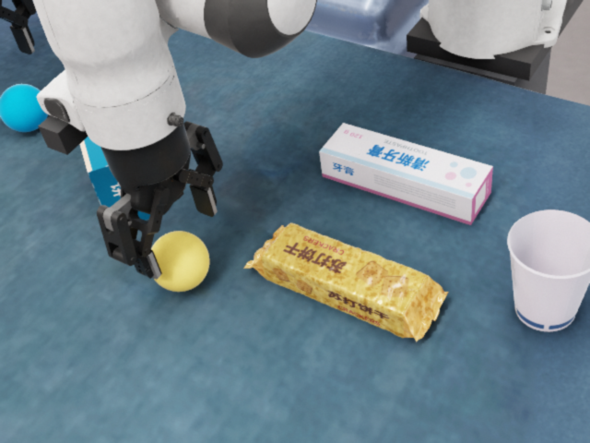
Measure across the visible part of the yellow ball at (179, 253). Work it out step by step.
Real size ≈ 6.1 cm
Edges: (178, 230), (183, 291)
Size in pixels = √((183 − 178)² + (291 − 230)²) = 61 px
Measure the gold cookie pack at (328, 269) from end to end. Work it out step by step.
Real size ≈ 19.7 cm
Edges: (265, 242), (437, 316)
Size in pixels = √((437 − 265)² + (316 − 242)²) = 187 px
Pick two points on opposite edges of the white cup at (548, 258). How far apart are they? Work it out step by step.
Real size ≈ 11.3 cm
Edges: (548, 209), (548, 331)
Size in pixels = 331 − 209 = 122 px
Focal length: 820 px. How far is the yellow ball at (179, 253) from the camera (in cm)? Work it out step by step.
Distance from the camera = focal length × real size ÷ size in pixels = 820 × 6.1 ÷ 61 = 82.0 cm
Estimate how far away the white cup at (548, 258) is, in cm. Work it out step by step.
Distance from the camera = focal length × real size ÷ size in pixels = 820 × 11.3 ÷ 122 = 76.0 cm
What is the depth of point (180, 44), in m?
1.18
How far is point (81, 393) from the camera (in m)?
0.77
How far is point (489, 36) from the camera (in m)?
1.02
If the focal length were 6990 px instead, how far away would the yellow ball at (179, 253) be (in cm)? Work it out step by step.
Distance from the camera = focal length × real size ÷ size in pixels = 6990 × 6.1 ÷ 61 = 699.0 cm
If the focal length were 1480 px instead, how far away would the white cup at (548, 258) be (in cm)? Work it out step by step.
Distance from the camera = focal length × real size ÷ size in pixels = 1480 × 11.3 ÷ 122 = 137.1 cm
